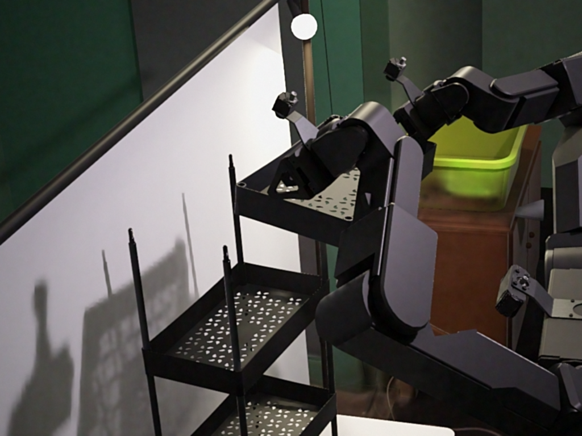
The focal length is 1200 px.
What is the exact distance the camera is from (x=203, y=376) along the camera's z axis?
1947 mm

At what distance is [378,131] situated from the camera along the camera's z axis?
156.0 cm

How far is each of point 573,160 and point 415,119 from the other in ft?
0.919

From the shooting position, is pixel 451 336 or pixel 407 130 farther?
pixel 407 130

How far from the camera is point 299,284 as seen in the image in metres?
2.205

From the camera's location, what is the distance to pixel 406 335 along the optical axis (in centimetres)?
138.9

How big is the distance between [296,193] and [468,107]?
15.18 inches

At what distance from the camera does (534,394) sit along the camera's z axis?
1499mm

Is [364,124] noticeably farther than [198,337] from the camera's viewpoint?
No

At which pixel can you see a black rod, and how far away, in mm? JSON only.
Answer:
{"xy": [232, 170], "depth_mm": 2154}

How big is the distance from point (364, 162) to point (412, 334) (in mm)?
287

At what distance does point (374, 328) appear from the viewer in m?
1.363

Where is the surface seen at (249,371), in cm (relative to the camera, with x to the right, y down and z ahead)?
(-6.7, 24.8, 193.8)

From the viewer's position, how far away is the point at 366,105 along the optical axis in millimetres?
1594

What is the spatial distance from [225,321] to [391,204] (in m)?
0.753

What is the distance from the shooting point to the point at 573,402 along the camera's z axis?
151.8 cm

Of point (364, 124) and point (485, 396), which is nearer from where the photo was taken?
point (485, 396)

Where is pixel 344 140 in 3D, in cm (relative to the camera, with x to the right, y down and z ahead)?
(7.0, -10.2, 157.1)
